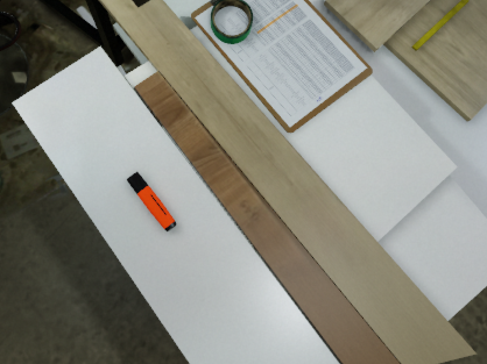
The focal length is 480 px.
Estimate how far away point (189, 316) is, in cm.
80.5
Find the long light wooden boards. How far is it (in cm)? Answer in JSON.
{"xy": [322, 214], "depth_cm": 86.9}
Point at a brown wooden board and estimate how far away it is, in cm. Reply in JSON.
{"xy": [359, 354], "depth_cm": 80.3}
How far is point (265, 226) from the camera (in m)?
0.856
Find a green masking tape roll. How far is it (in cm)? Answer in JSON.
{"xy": [237, 1], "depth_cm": 98.3}
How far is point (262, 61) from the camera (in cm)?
96.8
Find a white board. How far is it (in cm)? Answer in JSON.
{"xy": [268, 363], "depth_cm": 79.2}
